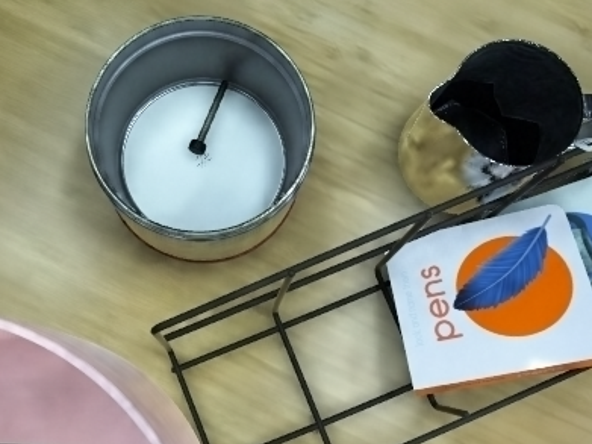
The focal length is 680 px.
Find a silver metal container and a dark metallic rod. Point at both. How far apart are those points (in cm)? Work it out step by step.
Silver metal container: pixel (138, 147), depth ≈ 39.2 cm
Dark metallic rod: pixel (200, 147), depth ≈ 38.3 cm
Gap across the image ≈ 3.6 cm
Depth gap = 39.2 − 38.3 = 0.9 cm
Total distance = √(gap across the image² + depth gap²) = √(3.6² + 0.9²) = 3.7 cm
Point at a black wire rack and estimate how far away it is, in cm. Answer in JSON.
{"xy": [286, 285], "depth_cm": 31.4}
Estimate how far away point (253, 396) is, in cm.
39.6
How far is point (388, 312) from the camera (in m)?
0.405
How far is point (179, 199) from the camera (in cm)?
38.7
